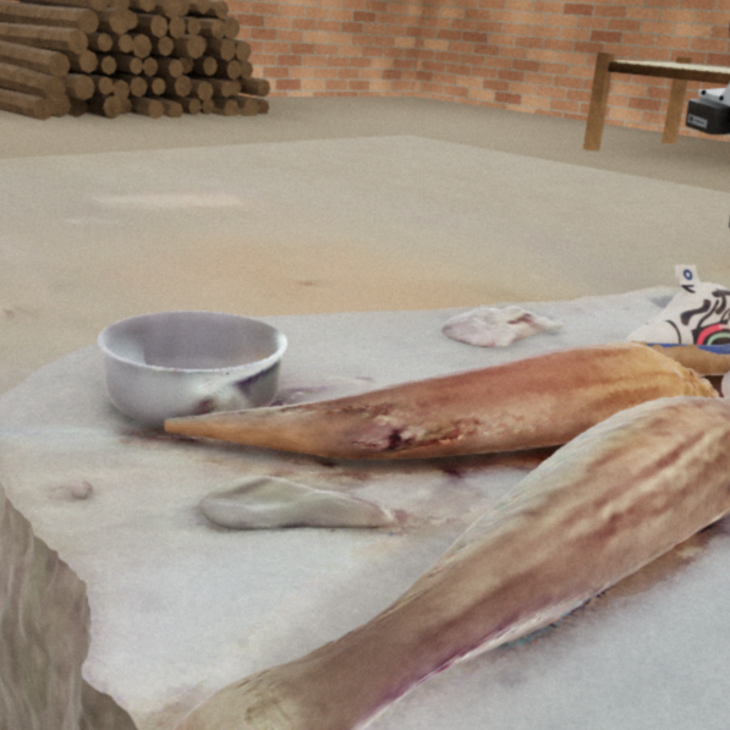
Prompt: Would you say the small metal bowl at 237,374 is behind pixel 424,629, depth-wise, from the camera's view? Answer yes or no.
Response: yes

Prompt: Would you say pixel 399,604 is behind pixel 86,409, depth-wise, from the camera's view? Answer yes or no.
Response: no

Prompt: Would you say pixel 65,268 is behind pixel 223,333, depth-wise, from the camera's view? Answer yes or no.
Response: yes

